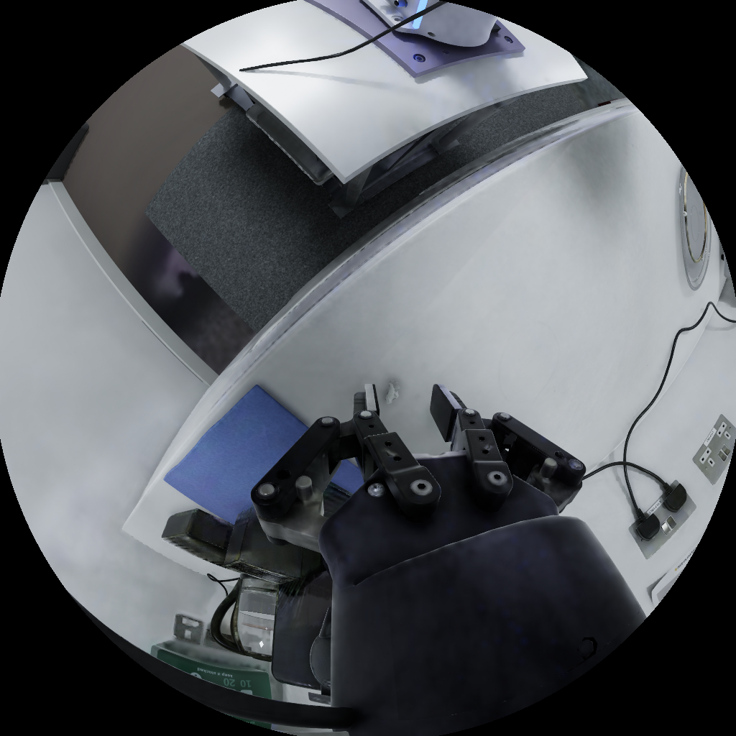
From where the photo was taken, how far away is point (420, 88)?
0.186 metres

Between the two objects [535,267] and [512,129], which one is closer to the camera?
[535,267]

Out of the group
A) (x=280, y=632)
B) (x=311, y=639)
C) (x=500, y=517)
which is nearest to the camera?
(x=500, y=517)

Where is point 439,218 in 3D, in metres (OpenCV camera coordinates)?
(0.051, -0.106, 0.157)

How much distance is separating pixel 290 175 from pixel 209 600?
1536 mm

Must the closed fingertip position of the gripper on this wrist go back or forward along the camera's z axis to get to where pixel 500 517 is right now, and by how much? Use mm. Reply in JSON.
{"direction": "back", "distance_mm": 106}

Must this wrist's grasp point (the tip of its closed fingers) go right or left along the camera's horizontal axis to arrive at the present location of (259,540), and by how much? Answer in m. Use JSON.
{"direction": "left", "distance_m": 0.157}

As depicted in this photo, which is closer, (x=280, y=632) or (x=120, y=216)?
(x=280, y=632)

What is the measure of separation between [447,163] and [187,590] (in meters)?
1.797

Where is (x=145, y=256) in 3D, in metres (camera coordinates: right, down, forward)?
(-1.076, -0.537, 0.837)

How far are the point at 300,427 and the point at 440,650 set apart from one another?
21.9 centimetres

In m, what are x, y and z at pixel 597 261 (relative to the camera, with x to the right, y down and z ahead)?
(0.235, -0.109, 0.174)

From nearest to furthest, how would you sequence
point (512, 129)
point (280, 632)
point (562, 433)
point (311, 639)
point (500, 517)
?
point (500, 517), point (311, 639), point (280, 632), point (562, 433), point (512, 129)

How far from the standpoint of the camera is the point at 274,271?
3.210ft

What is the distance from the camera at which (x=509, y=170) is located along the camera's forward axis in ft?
0.454

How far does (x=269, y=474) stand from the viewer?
8.1 cm

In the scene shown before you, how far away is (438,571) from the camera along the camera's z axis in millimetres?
33

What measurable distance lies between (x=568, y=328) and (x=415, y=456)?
0.761ft

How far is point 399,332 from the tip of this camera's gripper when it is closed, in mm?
54

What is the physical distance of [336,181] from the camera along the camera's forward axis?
76.9cm

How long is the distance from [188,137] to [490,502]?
1447 mm

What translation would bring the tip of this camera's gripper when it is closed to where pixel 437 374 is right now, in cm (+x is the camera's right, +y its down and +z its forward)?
(3.7, -1.4, 4.8)

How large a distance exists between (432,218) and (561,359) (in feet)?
0.663

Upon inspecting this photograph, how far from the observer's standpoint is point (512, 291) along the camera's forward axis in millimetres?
187

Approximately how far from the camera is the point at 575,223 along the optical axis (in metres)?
0.157

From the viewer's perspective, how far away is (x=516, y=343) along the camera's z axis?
8.30 inches

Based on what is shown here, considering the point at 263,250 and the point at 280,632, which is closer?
the point at 280,632
